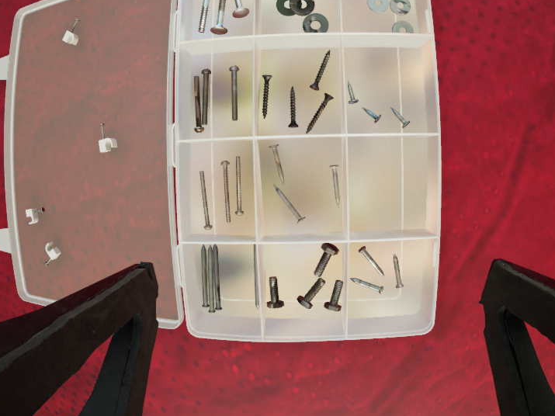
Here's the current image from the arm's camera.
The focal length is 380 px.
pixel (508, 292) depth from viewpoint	7.7 centimetres
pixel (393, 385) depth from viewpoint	24.2 centimetres
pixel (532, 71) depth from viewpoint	20.4 centimetres
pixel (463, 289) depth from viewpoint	22.8 centimetres
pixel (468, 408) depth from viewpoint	23.9 centimetres
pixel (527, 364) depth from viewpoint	7.2 centimetres
